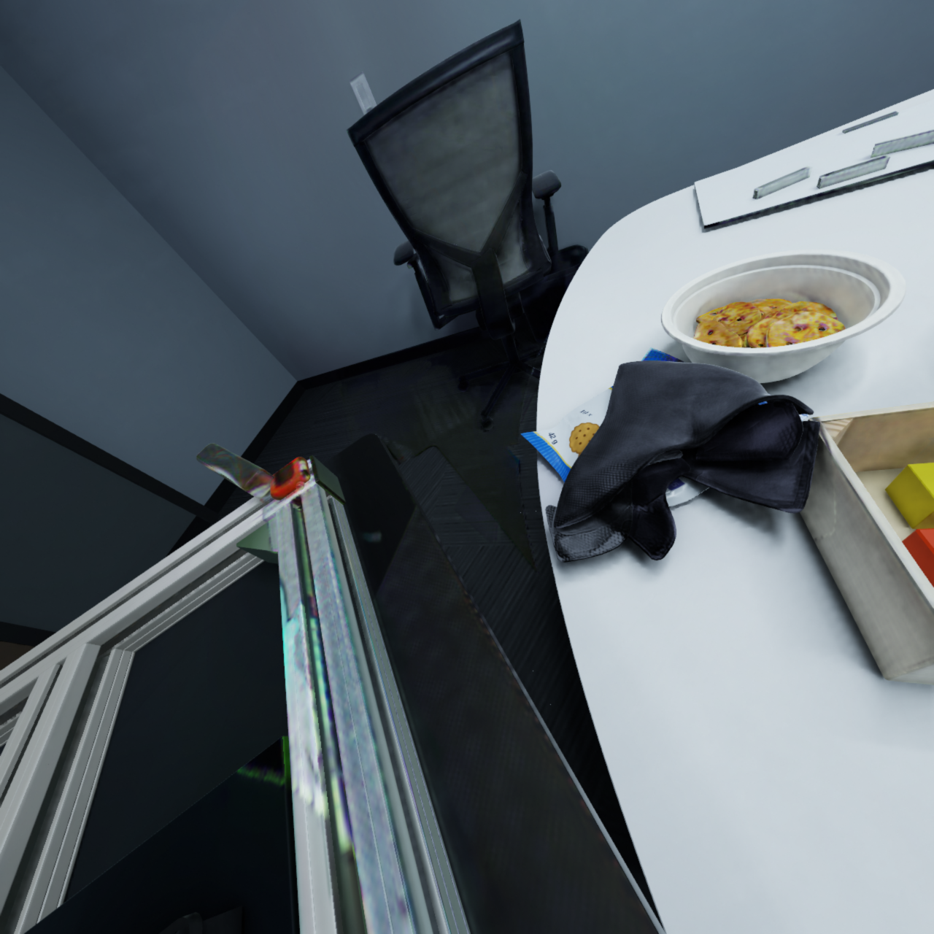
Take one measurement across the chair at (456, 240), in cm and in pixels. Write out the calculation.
True size ≈ 71.7 cm
Edges: (394, 263), (553, 207)
Size in pixels = √((553 − 394)² + (263 − 207)²) = 169 px
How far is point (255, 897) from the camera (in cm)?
10.8
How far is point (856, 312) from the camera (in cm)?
26.7
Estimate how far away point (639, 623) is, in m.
0.223
